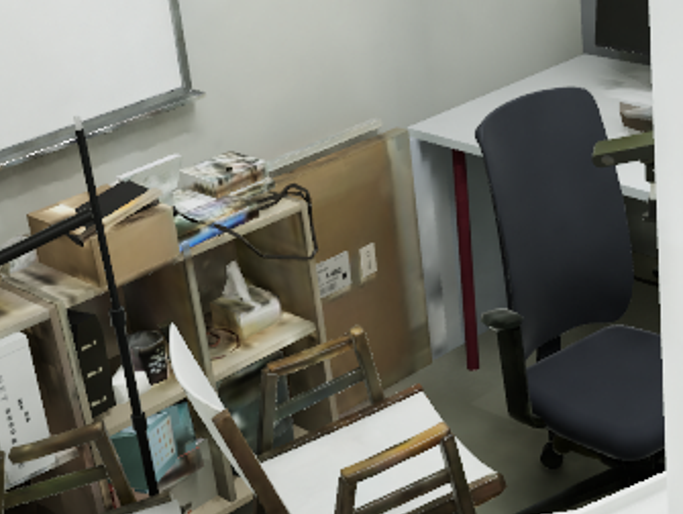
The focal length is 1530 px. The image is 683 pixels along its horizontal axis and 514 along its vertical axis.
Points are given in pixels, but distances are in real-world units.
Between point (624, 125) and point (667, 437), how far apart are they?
3.141 metres

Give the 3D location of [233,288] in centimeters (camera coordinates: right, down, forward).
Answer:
(-26.4, 7.8, 377.6)

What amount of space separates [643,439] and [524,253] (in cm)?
51.7

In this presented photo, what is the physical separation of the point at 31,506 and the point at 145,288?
59.9 centimetres

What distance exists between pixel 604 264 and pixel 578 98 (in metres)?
0.409

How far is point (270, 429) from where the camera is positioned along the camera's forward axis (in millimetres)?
3423

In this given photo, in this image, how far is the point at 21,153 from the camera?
11.456ft

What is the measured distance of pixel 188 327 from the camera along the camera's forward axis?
3.580m

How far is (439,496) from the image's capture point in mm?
3138

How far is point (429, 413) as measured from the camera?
11.272ft

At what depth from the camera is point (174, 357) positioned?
310.6 centimetres

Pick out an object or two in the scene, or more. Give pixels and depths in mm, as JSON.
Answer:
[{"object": "office chair", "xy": [584, 268], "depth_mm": 3674}]

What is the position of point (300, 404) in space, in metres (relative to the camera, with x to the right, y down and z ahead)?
(-0.091, 0.332, 3.434)

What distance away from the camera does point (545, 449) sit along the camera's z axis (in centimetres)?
394.0

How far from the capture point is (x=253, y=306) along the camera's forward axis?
3.779 m
